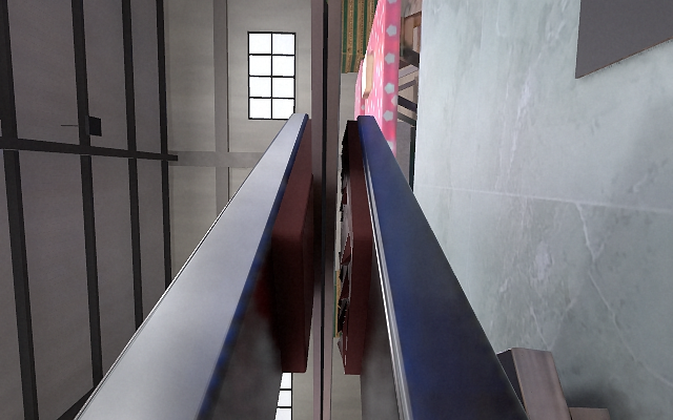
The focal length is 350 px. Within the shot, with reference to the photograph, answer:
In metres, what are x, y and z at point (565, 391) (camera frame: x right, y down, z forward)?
(0.249, 0.197, 0.378)

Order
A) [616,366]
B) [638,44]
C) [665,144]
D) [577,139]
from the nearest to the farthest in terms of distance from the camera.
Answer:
1. [665,144]
2. [638,44]
3. [616,366]
4. [577,139]

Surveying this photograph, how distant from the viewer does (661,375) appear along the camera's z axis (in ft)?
0.877

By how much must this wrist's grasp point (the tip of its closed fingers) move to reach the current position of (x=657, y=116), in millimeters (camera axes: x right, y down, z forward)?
(256, -65, 200)

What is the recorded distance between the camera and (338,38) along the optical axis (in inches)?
1.53

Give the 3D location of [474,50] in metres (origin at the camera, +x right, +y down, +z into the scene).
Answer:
(0.259, -0.298, 0.650)

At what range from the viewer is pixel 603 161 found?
1.086ft

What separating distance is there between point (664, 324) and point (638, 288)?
0.032 metres

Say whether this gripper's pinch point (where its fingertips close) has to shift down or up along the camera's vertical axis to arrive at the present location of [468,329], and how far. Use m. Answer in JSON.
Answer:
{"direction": "down", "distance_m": 0.017}

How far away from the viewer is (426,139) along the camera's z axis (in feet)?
3.239

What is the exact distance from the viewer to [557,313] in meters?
0.393

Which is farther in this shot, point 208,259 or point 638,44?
point 638,44

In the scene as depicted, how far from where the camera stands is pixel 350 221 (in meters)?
0.037

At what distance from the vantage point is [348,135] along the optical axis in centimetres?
6.0

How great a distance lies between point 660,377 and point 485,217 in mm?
341

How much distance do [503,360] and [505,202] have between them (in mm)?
242

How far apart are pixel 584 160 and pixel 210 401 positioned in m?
0.431

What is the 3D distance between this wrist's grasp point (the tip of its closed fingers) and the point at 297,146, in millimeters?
22

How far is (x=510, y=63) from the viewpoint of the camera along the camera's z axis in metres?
0.514

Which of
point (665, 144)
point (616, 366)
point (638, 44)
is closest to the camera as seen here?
point (665, 144)

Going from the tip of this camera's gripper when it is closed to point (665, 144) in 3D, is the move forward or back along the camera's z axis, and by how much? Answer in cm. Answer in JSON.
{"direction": "forward", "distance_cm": 19.3}

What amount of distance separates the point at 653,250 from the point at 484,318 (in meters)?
0.342

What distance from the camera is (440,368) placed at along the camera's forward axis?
20mm

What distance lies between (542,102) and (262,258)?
500 mm

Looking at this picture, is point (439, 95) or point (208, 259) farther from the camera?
point (439, 95)

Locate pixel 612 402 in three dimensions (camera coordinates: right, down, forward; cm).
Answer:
(24.9, 17.4, 31.4)

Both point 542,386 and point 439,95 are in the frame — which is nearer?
point 542,386
